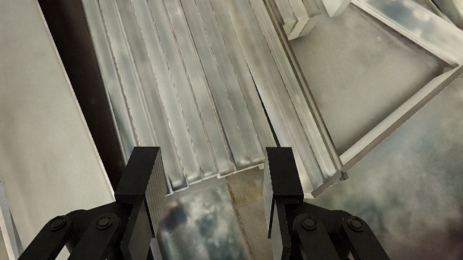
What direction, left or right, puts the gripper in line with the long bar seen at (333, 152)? From what I can see, right.
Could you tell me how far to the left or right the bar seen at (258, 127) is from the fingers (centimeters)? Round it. For the bar seen at (258, 127): 2 cm to the right.
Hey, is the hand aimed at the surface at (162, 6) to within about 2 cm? Nope
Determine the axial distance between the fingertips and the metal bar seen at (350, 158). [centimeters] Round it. Looks like 8 cm.
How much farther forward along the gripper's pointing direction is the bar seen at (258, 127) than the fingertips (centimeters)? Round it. 9 cm.
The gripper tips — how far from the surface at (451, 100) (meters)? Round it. approx 0.25 m
